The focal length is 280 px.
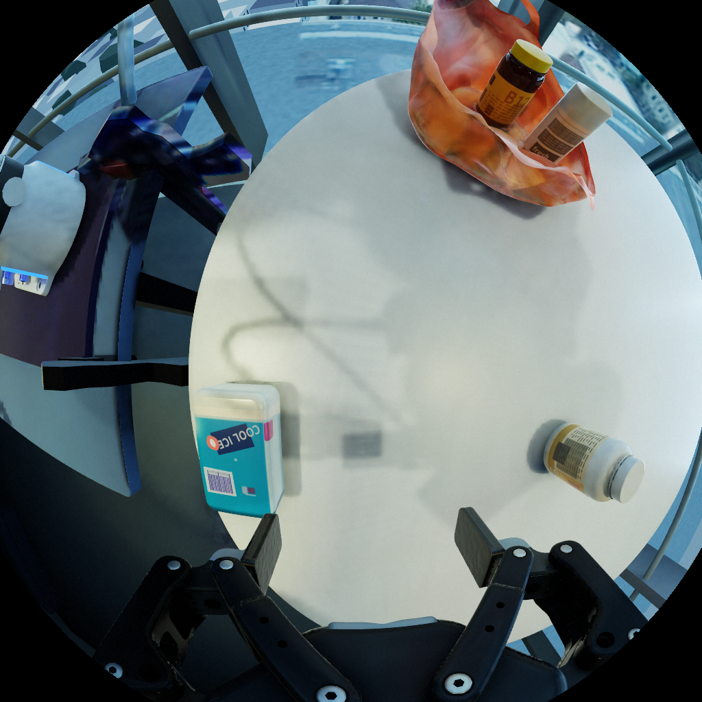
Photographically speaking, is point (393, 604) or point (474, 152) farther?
point (393, 604)

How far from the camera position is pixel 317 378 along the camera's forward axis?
210 mm

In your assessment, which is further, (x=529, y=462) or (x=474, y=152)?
(x=529, y=462)

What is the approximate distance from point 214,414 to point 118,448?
183 millimetres

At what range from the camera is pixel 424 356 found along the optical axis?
0.211 metres

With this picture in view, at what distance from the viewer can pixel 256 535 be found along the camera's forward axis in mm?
90

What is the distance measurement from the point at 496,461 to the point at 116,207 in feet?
1.603

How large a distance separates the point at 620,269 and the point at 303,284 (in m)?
0.365

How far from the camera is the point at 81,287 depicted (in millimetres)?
201

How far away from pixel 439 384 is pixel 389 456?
71mm

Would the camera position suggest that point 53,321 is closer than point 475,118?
No

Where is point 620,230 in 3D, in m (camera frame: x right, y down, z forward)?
(0.348, -0.155, 0.211)

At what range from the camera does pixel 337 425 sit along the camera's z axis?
21.1cm

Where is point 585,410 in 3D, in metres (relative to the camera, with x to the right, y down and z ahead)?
(0.245, 0.062, 0.213)

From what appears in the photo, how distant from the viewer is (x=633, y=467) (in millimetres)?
113

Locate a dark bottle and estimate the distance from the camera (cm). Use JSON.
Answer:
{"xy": [512, 96], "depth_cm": 15.5}

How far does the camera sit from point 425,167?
0.682 ft

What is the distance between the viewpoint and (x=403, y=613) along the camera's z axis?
215mm

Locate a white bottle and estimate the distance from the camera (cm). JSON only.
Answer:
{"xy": [581, 468], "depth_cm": 15.6}

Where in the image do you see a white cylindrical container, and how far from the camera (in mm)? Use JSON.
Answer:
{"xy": [546, 139], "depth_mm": 163}
